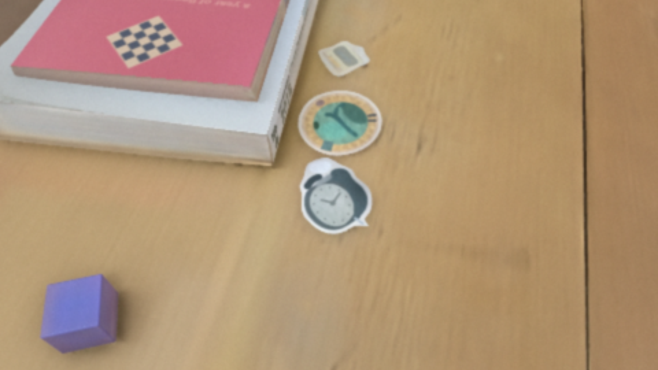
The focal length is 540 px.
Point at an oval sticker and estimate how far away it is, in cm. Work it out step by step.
Location: (342, 126)
Opposite edges: (298, 123), (380, 123)
Span in pixels = 380 - 298 = 82 px
Actual span ≈ 6.2 cm
Distance from the camera = focal length * actual span / span in pixels = 540 * 6.2 / 82 = 40.8 cm
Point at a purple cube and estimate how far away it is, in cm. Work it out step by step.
Location: (76, 302)
Opposite edges: (71, 279), (85, 347)
Span in pixels = sqrt((85 - 71)^2 + (347 - 279)^2) = 69 px
Actual span ≈ 3.8 cm
Distance from the camera = focal length * actual span / span in pixels = 540 * 3.8 / 69 = 29.7 cm
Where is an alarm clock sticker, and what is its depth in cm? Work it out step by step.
Location: (326, 187)
Opposite edges: (301, 195), (371, 195)
Span in pixels = 371 - 301 = 70 px
Actual span ≈ 4.8 cm
Distance from the camera = focal length * actual span / span in pixels = 540 * 4.8 / 70 = 37.0 cm
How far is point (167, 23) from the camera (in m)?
0.391
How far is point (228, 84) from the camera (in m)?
0.356
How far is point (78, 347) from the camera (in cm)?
29.5
